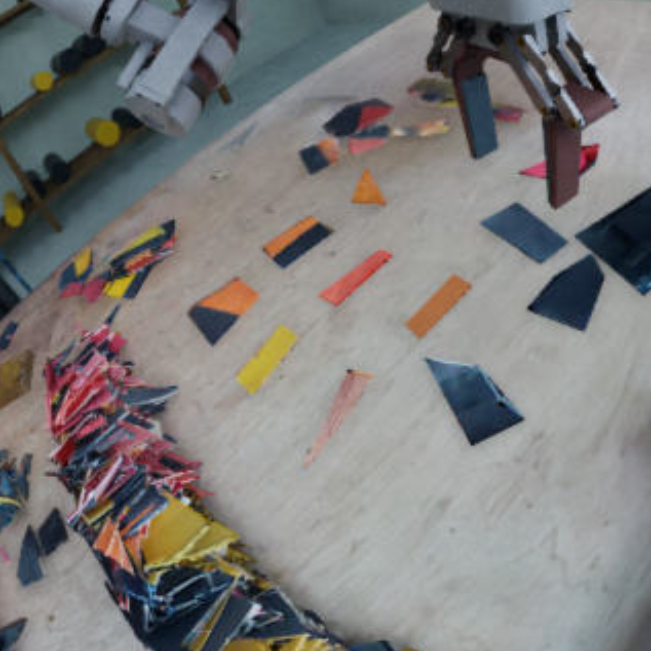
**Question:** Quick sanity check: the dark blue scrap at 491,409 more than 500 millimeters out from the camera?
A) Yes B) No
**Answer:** B

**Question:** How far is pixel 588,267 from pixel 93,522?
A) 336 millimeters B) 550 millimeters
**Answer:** A

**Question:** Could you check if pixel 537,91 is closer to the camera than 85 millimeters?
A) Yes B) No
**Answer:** B

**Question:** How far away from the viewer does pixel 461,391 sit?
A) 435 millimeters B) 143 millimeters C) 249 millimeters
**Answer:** C

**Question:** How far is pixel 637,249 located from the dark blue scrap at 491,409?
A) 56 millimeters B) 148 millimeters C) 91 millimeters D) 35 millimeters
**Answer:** B

